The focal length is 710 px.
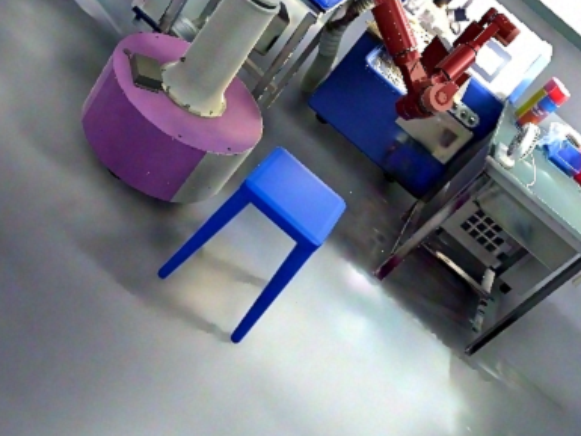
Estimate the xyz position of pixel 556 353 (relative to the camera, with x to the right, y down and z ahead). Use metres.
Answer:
(1.193, 0.607, 3.265)

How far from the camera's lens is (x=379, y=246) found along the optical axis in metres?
2.990

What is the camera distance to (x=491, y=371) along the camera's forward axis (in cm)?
288.6

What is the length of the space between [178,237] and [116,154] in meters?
0.343

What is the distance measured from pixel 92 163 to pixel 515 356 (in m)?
1.915

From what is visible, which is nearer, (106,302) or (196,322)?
(106,302)

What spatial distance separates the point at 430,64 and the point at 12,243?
1263 mm

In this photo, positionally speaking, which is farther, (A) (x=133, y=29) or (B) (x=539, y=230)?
(A) (x=133, y=29)

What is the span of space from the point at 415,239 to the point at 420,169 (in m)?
0.497

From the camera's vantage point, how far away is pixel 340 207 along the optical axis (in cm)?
213.2

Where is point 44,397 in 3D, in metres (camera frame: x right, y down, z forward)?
(-0.595, 0.433, 1.743)

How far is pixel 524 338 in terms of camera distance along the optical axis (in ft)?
10.468

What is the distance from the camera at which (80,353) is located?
187.2 centimetres

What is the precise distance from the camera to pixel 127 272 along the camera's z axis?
212.8cm

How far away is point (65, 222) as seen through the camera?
2.108m

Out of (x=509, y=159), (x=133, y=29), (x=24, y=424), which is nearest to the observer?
(x=24, y=424)

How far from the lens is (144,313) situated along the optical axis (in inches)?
81.56
